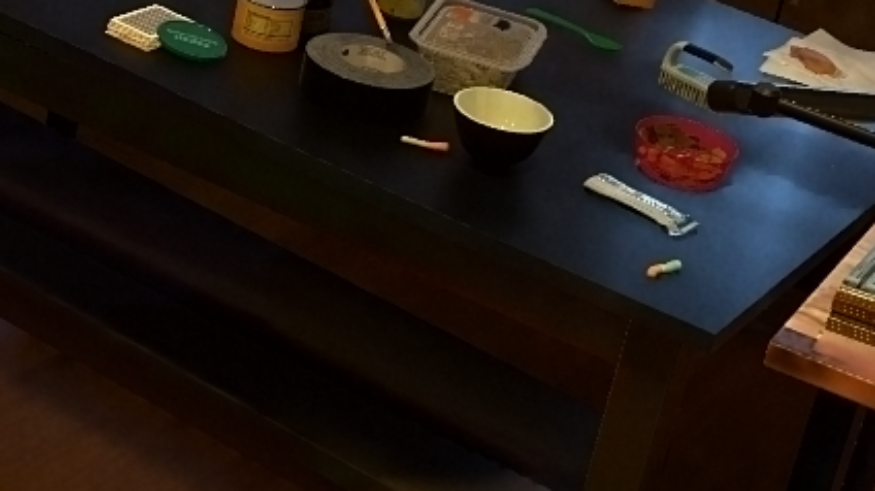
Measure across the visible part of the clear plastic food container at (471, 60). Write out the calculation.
Real span ~ 14.4 cm
Edges: (409, 33), (525, 66)
Apparent span = sqrt((525 - 409)**2 + (66 - 33)**2) = 121 px
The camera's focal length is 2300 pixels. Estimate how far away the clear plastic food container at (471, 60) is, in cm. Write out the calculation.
Distance from the camera = focal length * real span / apparent span = 2300 * 14.4 / 121 = 273.7 cm
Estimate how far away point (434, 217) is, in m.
2.46
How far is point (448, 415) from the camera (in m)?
2.64
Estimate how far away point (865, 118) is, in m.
2.03
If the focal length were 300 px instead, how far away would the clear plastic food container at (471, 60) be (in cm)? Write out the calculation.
Distance from the camera = focal length * real span / apparent span = 300 * 14.4 / 121 = 35.7 cm
